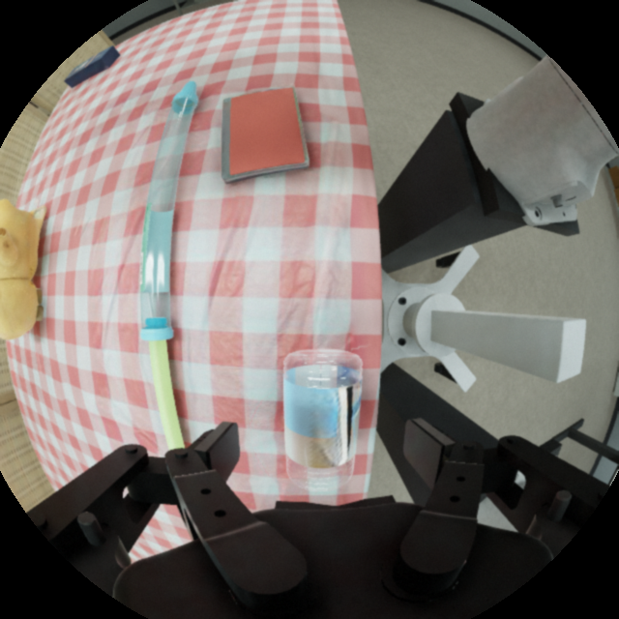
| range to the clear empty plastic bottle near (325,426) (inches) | 5.8 |
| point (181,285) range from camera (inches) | 8.0 |
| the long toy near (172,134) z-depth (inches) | 6.7 |
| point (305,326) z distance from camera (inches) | 8.0 |
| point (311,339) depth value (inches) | 8.0 |
